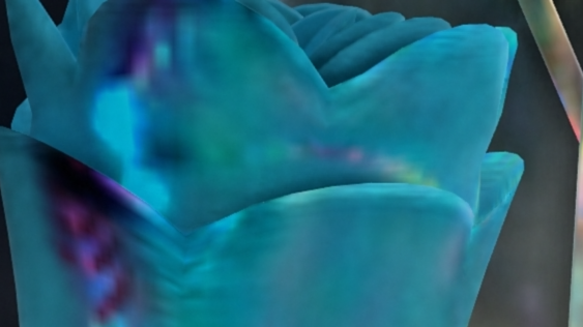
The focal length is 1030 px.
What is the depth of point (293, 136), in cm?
9.7
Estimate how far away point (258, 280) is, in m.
0.10
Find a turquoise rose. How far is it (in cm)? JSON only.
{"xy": [166, 253], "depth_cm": 9.8}
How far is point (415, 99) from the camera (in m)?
0.10
